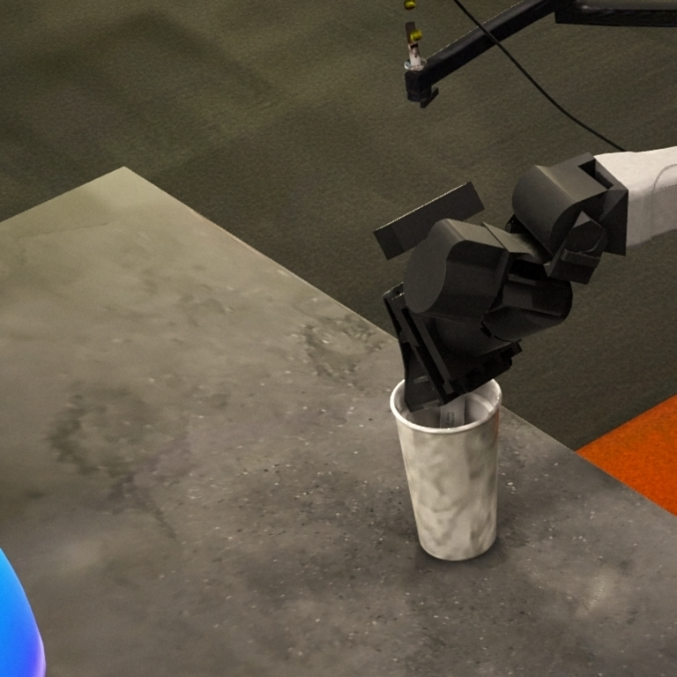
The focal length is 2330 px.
Operator: Which is closer: the spot at (644, 648), the spot at (381, 424)? Tell me briefly.
Robot: Going with the spot at (644, 648).
Operator: Looking at this photo, what's the depth of the spot at (1, 383)? A rough figure will do. Tell me briefly.
Robot: 2.2 m from the camera.
Operator: Camera-to-spot at (34, 511) range? A rough figure will do. Tell me briefly.
Robot: About 2.1 m.
Operator: Estimate, in the real 3D scene, the distance from the spot at (381, 424) to the spot at (644, 648). A rough figure will do. Tell me briefly.
Robot: They're about 0.4 m apart.
Operator: Are the camera and the spot at (41, 528) less than 4 m apart? Answer yes or no.
Robot: yes
Operator: What's the depth to the spot at (322, 406)? A rough figure will do. Tell me briefly.
Robot: Looks like 2.2 m.
Operator: What is the distance between the camera and the spot at (366, 420)? A rough figure will do. Tell me briefly.
Robot: I'd say 2.1 m.
